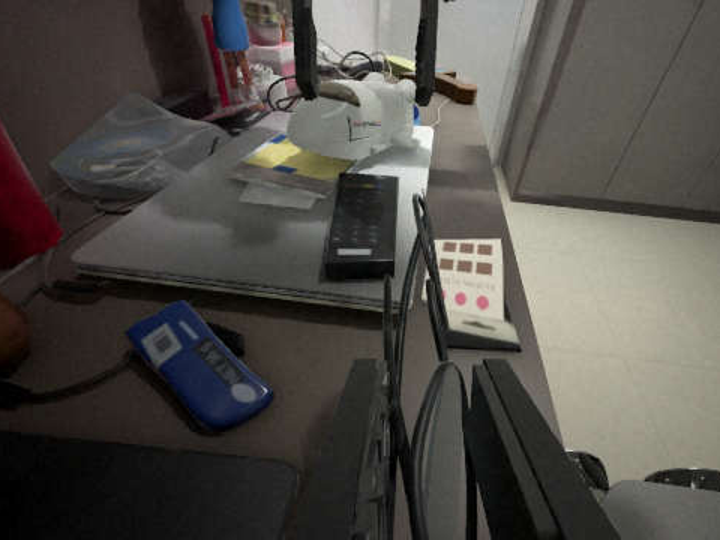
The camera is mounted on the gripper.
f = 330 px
How far is the black handheld gadget located at (354, 249) from me, looking through this camera (millimeters)?
=> In camera coordinates, the black handheld gadget located at (354, 249) has a depth of 236 mm.
How much extra distance from the camera does the surface at (296, 192) have compared with the silver closed laptop located at (270, 242) (millimeters)?
=> Along the depth axis, the surface at (296, 192) lies beyond the silver closed laptop located at (270, 242) by 56 mm.
What is the depth value of the surface at (386, 171) (millimeters)?
=> The camera sees the surface at (386, 171) at a depth of 366 mm.
Let me know the depth of the surface at (485, 224). Give it in millimeters.
=> In camera coordinates, the surface at (485, 224) has a depth of 326 mm.
Say which is more distant from the camera: the surface at (282, 480) or the surface at (317, 369).
=> Depth comparison of the surface at (282, 480) and the surface at (317, 369): the farther is the surface at (317, 369).
distance camera the surface at (12, 428)
Give it in millimeters.
=> Relative to the camera, the surface at (12, 428) sits at a depth of 197 mm.
Does the surface at (257, 470) fall at a range of less than 70 mm from the camera?
=> no
Let me check the distance from the surface at (485, 224) to the black handheld gadget located at (354, 249). Give it in millimeters.
=> Going straight from the surface at (485, 224) to the black handheld gadget located at (354, 249) covers 166 mm.
